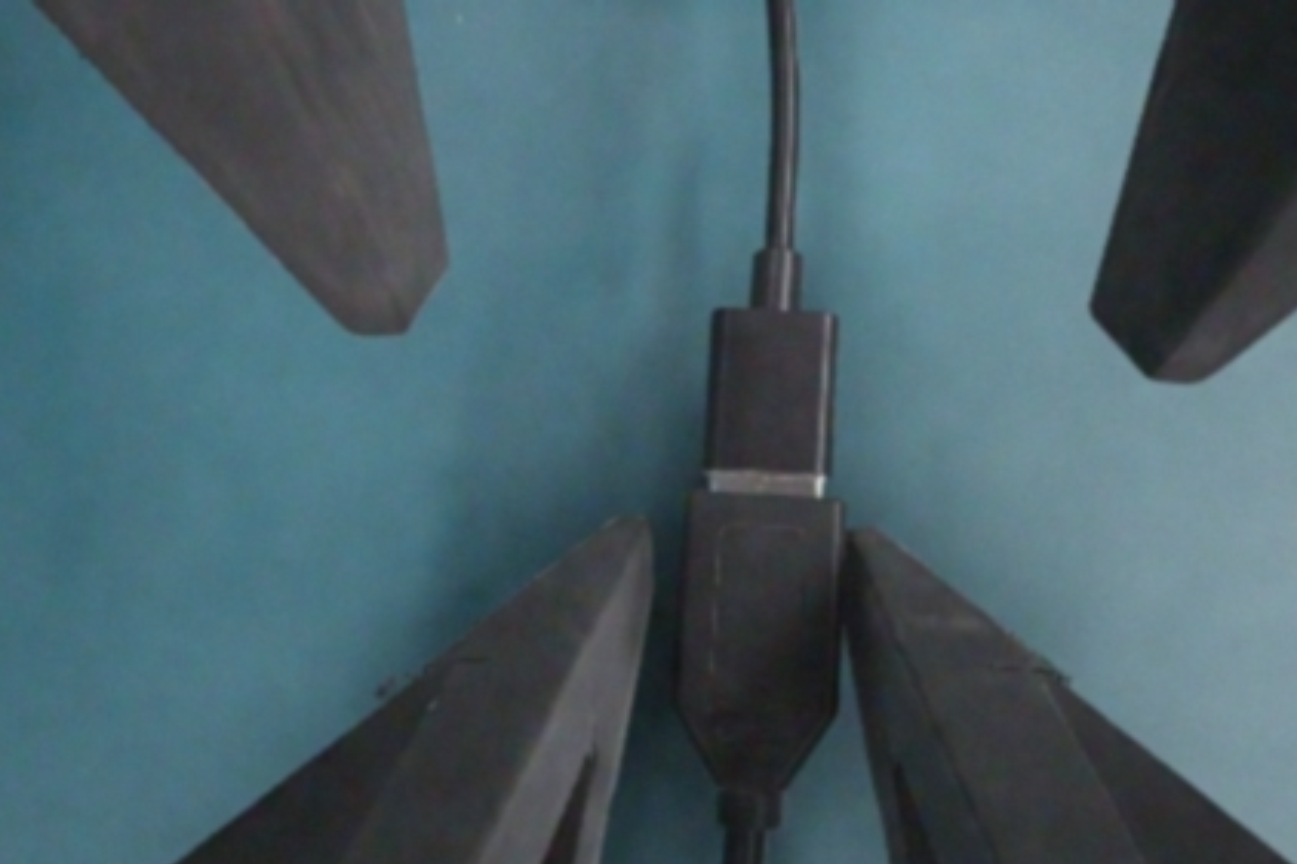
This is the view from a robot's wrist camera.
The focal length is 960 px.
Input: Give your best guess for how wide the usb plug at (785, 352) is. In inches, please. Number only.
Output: 0.5
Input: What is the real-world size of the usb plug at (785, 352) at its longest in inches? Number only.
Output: 1.1
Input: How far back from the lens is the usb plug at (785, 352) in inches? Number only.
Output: 4.0
